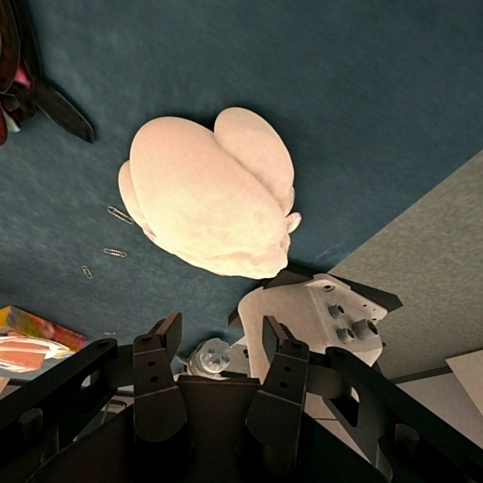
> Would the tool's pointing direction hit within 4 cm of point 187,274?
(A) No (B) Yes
A
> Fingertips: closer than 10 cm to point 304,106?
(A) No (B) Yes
A
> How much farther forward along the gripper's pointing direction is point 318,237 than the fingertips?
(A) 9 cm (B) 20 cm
A
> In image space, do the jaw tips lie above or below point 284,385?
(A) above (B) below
A
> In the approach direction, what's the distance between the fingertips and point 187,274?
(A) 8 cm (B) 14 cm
B
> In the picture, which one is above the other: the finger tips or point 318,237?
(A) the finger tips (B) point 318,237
B
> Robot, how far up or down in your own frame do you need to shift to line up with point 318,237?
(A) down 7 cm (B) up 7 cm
B
